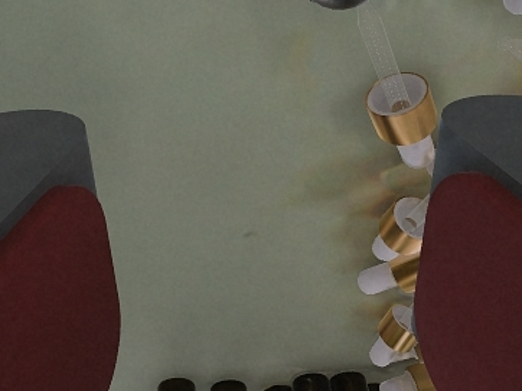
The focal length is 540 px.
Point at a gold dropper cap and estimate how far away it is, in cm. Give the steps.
Location: (411, 108)
Endpoints: (367, 93), (420, 75)
Size in pixels = sqrt((420 - 367)^2 + (93 - 75)^2) = 56 px
Real size: about 1.7 cm
Distance from the camera = focal length * real size / size in pixels = 540 * 1.7 / 56 = 16.4 cm
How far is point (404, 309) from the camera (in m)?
0.281
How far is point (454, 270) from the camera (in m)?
0.061
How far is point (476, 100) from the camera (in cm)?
7.1
